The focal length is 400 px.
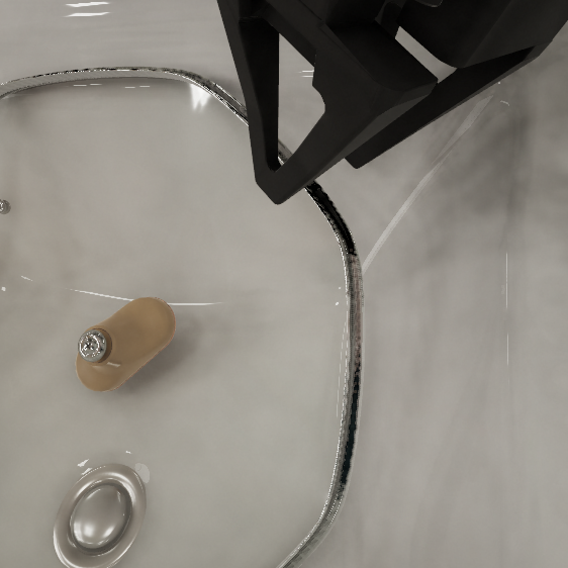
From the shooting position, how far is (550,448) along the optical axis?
0.394 ft

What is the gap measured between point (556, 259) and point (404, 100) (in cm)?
9.8

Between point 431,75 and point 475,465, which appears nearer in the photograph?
point 431,75

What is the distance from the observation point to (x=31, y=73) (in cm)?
23.6

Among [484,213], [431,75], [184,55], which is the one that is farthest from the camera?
[184,55]

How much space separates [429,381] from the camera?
0.558ft

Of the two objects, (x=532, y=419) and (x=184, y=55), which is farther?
(x=184, y=55)

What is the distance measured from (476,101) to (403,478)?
17.5 cm

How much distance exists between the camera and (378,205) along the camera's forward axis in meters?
0.235

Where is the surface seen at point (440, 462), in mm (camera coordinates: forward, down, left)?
(149, 68, -59)

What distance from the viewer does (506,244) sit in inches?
6.11

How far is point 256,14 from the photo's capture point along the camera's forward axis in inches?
4.28

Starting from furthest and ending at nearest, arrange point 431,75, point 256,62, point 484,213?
point 484,213, point 256,62, point 431,75

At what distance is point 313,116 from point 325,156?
112 mm

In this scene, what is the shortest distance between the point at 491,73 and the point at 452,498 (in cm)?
14.5

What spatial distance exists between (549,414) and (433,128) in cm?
14.5

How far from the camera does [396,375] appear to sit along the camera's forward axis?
0.195 m

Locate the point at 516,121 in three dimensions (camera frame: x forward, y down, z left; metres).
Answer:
(0.174, -0.070, -0.101)

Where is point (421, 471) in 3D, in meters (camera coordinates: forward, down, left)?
(0.156, 0.075, -0.055)

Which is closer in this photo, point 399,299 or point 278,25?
point 278,25

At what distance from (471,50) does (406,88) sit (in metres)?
0.022

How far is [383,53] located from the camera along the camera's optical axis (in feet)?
0.300

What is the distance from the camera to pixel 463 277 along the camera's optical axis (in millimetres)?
172
